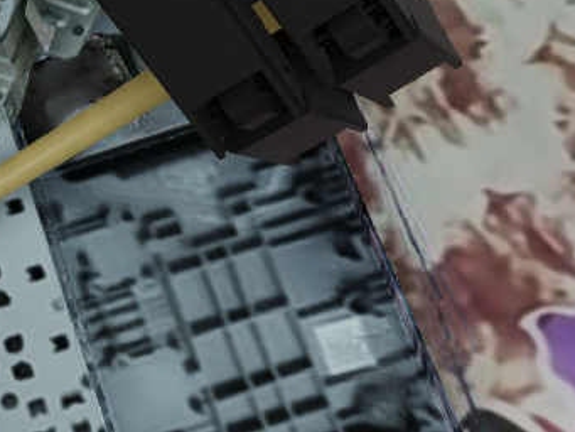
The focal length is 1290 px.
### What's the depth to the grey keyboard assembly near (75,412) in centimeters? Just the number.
32.0

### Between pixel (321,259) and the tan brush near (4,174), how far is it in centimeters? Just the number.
8.6

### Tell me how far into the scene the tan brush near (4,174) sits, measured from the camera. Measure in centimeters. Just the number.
33.3

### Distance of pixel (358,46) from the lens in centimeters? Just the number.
25.8

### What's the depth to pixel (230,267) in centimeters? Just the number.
34.0

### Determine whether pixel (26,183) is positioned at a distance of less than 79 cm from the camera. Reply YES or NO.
YES

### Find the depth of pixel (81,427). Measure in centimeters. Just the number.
31.8

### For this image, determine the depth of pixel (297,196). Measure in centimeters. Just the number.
34.9

